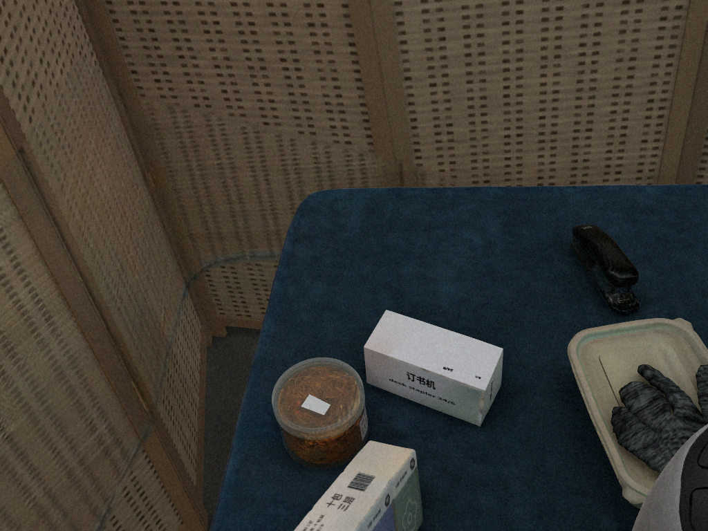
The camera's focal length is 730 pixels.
Is the surface at (x=113, y=193) nearer the camera than the white box @ (x=433, y=366), or is it the reverse?
The white box @ (x=433, y=366) is in front.

How much distance lies between the surface at (x=613, y=248) and the white box @ (x=433, y=366), point to point? In inches, please.
My estimate is 10.4 inches.

How much extra distance from the camera does the black stapler @ (x=599, y=263) have compared with the surface at (x=667, y=392)? In inches, please.
My estimate is 7.0 inches.

